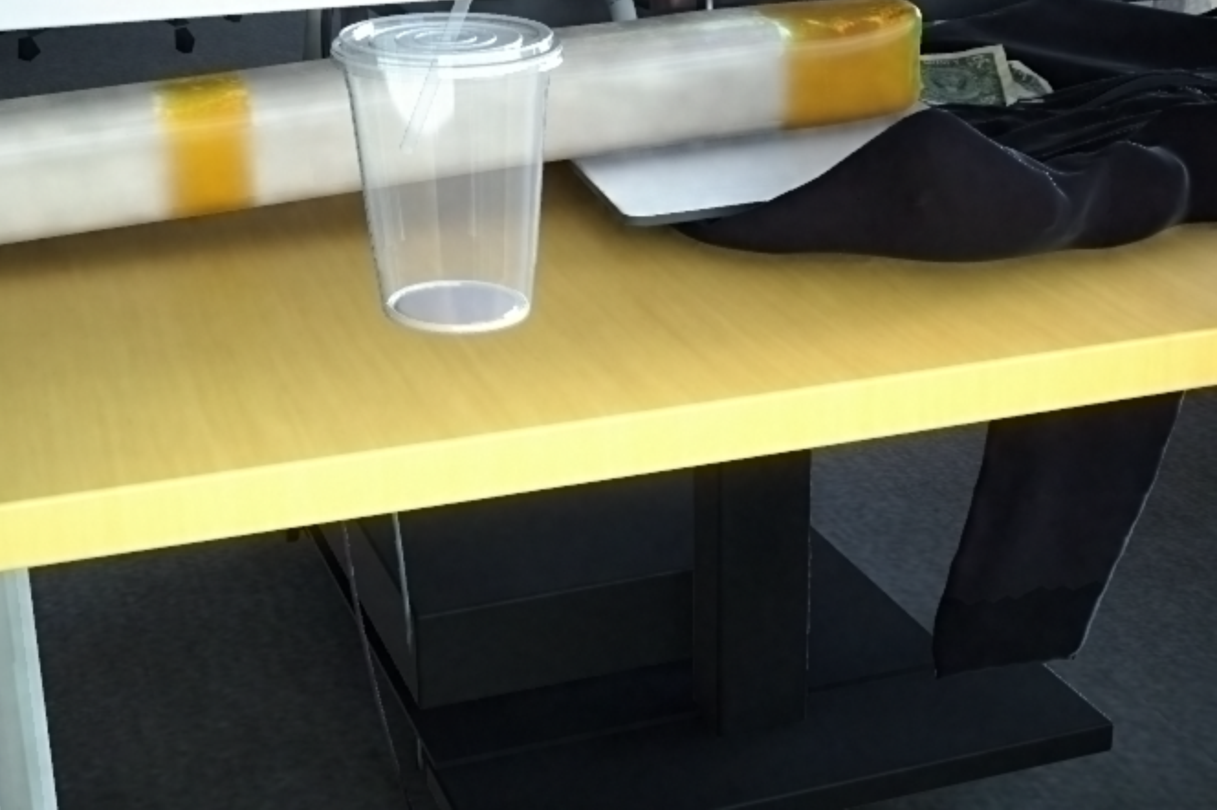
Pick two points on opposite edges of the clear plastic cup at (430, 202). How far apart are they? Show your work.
Actual size ≈ 7.1 cm
Opposite edges: (364, 203), (540, 202)
Apparent size = √((540 − 364)² + (203 − 202)²) = 176 px
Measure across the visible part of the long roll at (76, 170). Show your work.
Actual size ≈ 6.7 cm
Opposite edges: (65, 92), (86, 230)
Apparent size = √((86 − 65)² + (230 − 92)²) = 140 px
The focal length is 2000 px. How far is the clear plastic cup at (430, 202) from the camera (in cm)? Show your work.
Depth = focal length × actual size / apparent size = 2000 × 7.1 / 176 = 80.7 cm
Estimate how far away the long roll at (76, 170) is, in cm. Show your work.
Depth = focal length × actual size / apparent size = 2000 × 6.7 / 140 = 95.7 cm
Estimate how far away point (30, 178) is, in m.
0.891
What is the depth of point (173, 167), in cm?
90.9
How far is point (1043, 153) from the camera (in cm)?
101.1
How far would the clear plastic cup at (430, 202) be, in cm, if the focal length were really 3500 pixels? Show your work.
Depth = focal length × actual size / apparent size = 3500 × 7.1 / 176 = 141.2 cm
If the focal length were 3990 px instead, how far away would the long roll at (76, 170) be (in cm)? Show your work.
Depth = focal length × actual size / apparent size = 3990 × 6.7 / 140 = 190.9 cm
